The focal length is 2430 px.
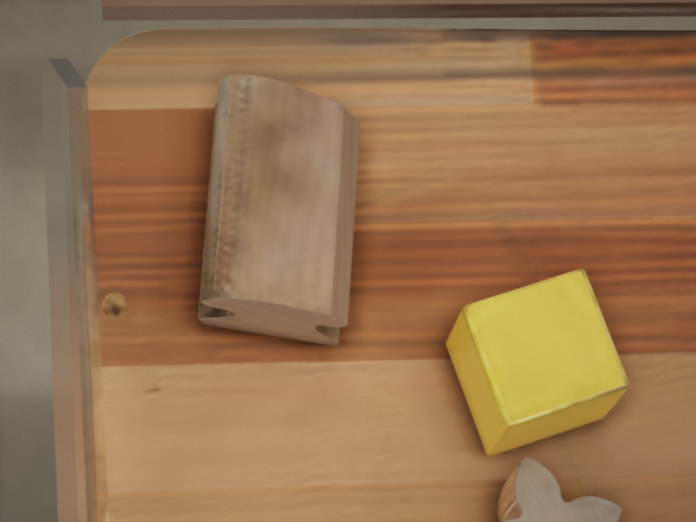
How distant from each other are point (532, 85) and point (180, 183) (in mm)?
86

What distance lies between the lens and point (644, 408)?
0.550 metres

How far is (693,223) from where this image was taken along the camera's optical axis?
1.851 feet

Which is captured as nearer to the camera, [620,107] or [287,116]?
[287,116]

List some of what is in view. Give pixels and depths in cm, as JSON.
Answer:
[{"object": "yellow cube", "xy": [561, 358], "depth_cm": 52.1}, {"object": "wooden grooved block", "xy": [259, 184], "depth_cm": 52.5}]

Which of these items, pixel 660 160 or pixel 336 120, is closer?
pixel 336 120

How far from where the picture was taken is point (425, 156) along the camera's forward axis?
563 millimetres

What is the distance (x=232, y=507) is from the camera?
0.535 metres

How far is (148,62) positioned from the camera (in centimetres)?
56.4

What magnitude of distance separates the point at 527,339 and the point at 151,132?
103 millimetres

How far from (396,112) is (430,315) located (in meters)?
0.049

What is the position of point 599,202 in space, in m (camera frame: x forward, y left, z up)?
(0.564, -0.058, 0.014)

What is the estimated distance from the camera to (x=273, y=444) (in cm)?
54.0

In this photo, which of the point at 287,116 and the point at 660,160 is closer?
the point at 287,116

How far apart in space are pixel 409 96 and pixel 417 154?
0.014 m

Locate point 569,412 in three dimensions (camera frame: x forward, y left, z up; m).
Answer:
(0.524, -0.048, -0.033)

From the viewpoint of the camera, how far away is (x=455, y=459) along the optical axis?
1.781ft

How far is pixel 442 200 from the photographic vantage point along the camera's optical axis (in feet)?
1.839
